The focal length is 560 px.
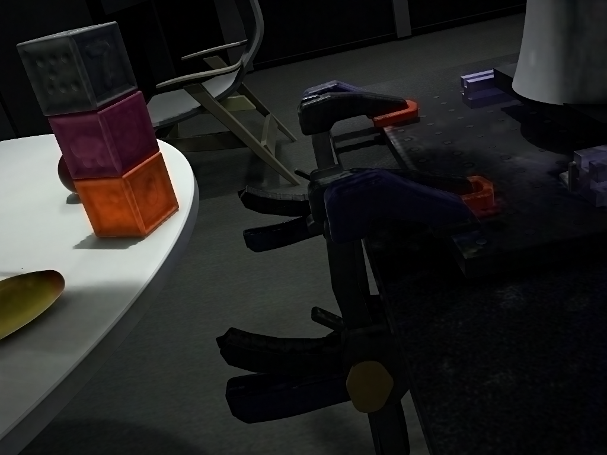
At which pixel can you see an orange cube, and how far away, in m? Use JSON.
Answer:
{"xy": [153, 200], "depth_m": 0.472}

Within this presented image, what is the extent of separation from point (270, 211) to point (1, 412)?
304 mm

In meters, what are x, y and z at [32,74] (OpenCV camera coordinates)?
(-0.203, -0.115, 0.423)

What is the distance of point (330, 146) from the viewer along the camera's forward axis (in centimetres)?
50.3

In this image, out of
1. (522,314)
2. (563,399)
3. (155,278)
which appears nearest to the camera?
(563,399)

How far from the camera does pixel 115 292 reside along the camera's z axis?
38.5 centimetres

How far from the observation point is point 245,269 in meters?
1.929

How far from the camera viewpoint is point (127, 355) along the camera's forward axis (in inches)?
63.76

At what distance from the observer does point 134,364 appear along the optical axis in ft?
5.155

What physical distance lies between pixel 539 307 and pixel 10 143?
0.896 metres

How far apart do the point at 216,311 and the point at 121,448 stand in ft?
1.717

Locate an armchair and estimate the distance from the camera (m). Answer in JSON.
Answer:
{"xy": [221, 70], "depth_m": 2.314}

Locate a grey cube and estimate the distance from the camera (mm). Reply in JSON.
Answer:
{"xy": [59, 66], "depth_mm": 413}

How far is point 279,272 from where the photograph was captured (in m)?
1.862

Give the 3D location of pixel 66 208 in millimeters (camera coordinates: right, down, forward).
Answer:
(-239, -19, 566)

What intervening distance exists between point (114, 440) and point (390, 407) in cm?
114.7

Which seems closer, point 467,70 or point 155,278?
point 155,278

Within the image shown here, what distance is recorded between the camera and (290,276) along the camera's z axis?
1.827 meters

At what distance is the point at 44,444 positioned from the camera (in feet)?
4.454

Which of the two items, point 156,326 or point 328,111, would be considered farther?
point 156,326
